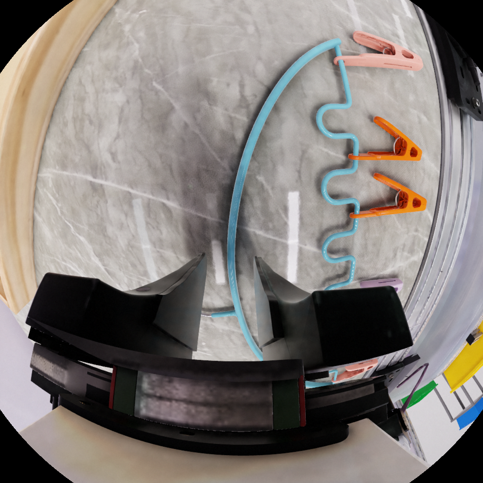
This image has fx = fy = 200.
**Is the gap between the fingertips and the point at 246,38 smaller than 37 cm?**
yes

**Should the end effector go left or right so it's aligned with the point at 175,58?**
Left!

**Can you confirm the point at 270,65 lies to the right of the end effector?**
yes

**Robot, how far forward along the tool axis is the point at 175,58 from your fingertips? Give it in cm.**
Approx. 8.0 cm.

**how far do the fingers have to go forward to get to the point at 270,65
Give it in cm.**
It's 7.7 cm.

